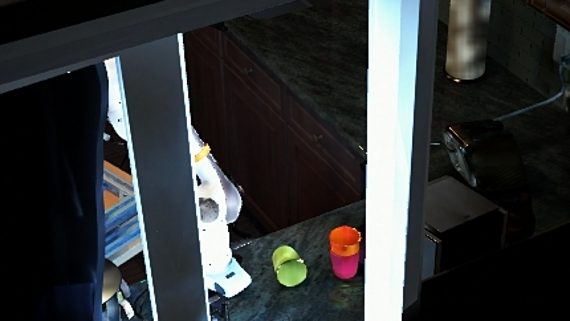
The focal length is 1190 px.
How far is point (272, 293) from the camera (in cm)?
287.6
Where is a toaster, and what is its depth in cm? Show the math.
Pixel: (501, 165)
Edges: (476, 120), (494, 194)
Size in pixels = √((494 − 476)² + (194 − 120)²) = 76 px
Physical size ≈ 20.6 cm
Distance = focal length × physical size / size in pixels = 1190 × 20.6 / 76 = 322.6 cm
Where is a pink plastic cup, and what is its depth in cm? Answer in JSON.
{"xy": [346, 267], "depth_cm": 288.3}
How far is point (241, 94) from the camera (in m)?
4.089
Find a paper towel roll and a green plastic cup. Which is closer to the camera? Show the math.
Paper towel roll: pixel (465, 55), depth ≈ 357.2 cm
Green plastic cup: pixel (285, 269), depth ≈ 294.2 cm
Comparison: 294.2 < 357.2
Answer: green plastic cup
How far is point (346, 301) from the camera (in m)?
2.859
